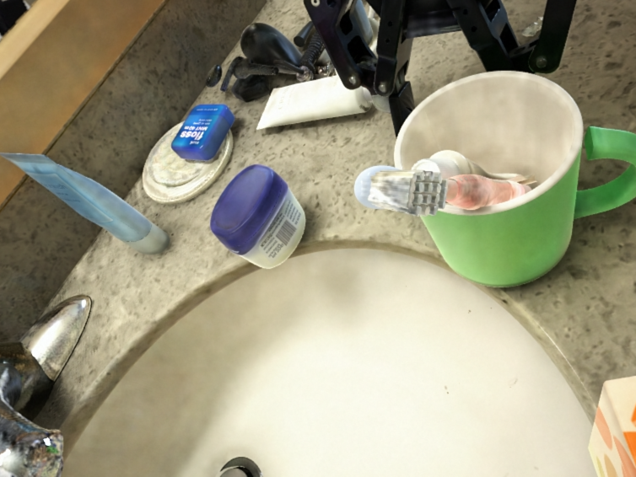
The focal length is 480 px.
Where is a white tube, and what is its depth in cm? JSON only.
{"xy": [318, 100], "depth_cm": 35.7}
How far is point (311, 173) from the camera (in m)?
0.357
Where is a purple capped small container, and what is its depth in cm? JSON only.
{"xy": [253, 203], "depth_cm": 28.5}
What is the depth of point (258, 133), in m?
0.405
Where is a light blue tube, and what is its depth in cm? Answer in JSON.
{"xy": [51, 174], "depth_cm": 30.4}
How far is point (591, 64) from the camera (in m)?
0.302
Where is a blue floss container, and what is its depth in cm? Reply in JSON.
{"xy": [210, 131], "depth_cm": 39.2}
